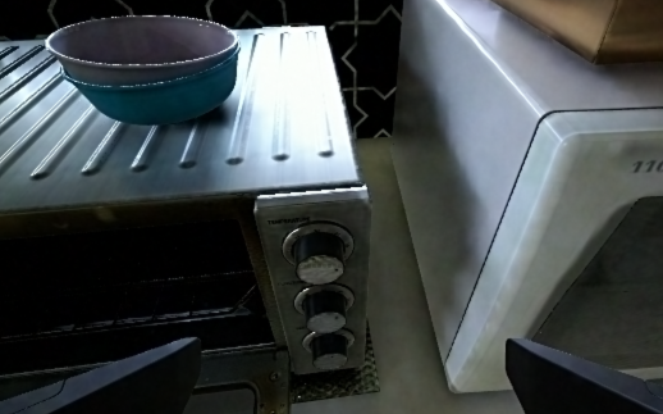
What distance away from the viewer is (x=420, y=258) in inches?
16.97

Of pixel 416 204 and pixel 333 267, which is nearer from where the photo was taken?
pixel 333 267

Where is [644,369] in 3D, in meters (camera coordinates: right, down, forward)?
(0.278, 0.144, 0.308)

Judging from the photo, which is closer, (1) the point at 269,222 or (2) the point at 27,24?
(1) the point at 269,222

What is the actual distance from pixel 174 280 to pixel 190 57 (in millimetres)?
214

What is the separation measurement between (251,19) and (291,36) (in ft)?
0.600

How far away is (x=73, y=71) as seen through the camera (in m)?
0.220

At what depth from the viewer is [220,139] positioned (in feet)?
0.806

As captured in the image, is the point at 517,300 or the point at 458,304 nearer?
the point at 517,300

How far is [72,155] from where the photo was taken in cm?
23.8

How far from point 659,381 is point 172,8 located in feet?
2.452

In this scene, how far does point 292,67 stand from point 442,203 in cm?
18.9

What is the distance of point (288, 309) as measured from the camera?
0.882 feet

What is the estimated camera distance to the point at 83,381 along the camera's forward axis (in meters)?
0.073

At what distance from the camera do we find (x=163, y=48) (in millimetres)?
301

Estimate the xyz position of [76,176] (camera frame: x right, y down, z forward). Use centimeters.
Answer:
(-15.2, -1.9, 22.2)

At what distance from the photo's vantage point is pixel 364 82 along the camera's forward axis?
614 mm
